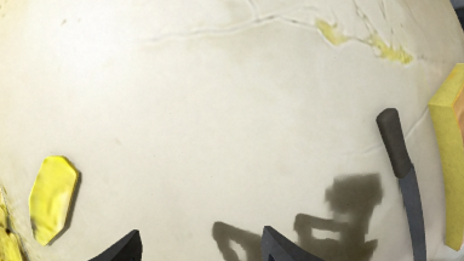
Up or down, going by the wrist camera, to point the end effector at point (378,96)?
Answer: up
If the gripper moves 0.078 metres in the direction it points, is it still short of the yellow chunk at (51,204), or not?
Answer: No
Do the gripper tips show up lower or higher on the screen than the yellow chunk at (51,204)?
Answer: Lower
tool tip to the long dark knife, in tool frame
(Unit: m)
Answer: 0.186 to the right, 0.001 up, 0.050 forward
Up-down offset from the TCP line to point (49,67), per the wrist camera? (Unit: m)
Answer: 0.089 up
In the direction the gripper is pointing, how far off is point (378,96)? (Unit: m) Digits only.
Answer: 0.078
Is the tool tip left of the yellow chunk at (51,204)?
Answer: No
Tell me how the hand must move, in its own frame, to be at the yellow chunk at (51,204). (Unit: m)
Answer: 0.137 to the left, 0.026 down, 0.053 forward
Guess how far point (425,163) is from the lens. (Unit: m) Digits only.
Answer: 0.180
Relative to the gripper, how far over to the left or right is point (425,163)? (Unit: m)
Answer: 0.251 to the right
